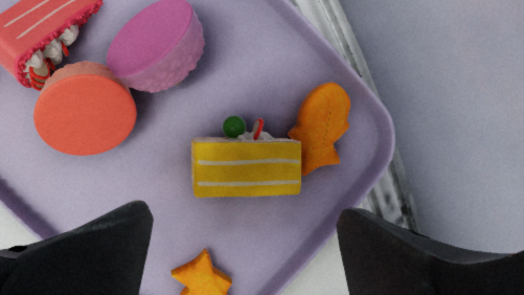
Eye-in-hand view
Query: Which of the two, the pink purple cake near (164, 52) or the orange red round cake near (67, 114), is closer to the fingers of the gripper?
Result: The pink purple cake.
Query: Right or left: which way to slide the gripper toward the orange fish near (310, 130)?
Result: Right.
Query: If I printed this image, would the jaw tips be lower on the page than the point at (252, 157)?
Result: Yes.
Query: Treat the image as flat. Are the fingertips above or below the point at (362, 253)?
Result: Above.
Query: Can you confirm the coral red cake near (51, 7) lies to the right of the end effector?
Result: No.
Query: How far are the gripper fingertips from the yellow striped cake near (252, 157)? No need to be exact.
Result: About 6 cm.
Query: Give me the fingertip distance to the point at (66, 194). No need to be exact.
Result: About 13 cm.
